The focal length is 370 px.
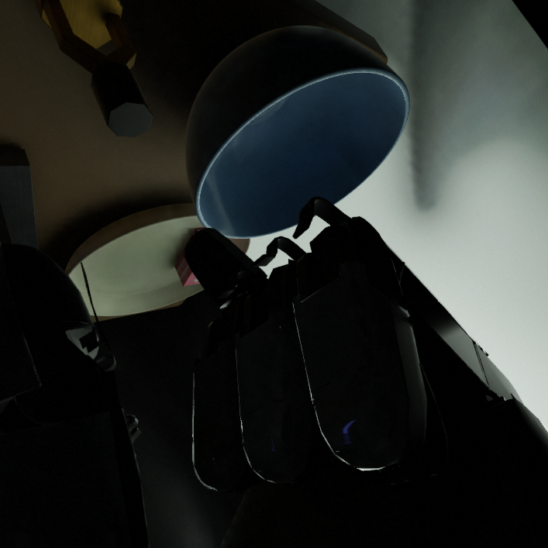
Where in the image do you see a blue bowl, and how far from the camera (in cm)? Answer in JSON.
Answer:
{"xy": [246, 129], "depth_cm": 28.9}

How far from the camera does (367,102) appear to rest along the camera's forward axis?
10.37 inches

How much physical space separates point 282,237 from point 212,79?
13.5cm

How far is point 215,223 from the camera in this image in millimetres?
264

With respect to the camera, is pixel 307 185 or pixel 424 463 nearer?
pixel 424 463

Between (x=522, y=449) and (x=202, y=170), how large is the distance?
179 mm

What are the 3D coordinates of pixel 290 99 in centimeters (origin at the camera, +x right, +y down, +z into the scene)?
(1.2, -12.7, 28.3)

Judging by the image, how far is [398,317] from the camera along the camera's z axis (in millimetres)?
64

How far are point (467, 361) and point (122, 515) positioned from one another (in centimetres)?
7.6

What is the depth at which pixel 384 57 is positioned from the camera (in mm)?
299

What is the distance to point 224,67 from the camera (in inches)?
7.83

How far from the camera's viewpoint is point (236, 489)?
0.255 ft

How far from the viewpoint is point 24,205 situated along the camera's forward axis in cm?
24.8

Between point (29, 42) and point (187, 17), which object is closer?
point (29, 42)

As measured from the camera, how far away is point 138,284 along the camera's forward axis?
0.443m

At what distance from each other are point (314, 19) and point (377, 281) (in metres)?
0.236

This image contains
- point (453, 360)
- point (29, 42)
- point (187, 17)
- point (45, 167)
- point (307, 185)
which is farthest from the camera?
point (307, 185)

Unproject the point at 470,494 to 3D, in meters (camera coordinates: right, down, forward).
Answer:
(0.034, 0.039, 0.061)
